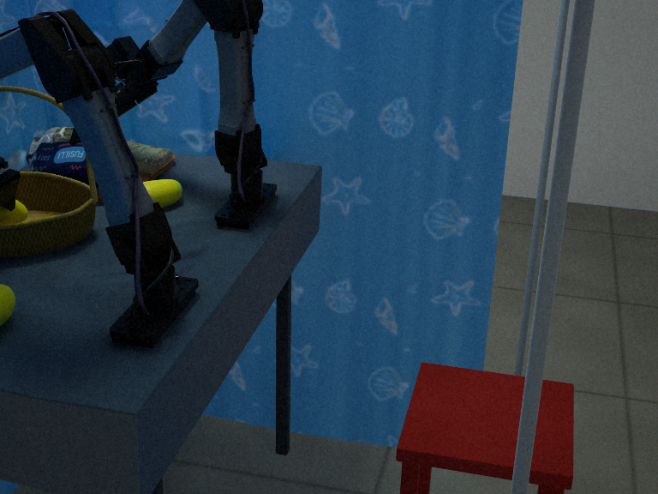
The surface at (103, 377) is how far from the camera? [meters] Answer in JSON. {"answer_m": 1.31}
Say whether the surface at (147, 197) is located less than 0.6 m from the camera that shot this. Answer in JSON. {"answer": false}
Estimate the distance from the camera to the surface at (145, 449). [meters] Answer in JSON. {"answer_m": 1.29}
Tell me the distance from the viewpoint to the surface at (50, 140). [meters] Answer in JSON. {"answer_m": 1.91}
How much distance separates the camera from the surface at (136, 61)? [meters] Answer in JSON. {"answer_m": 1.87}
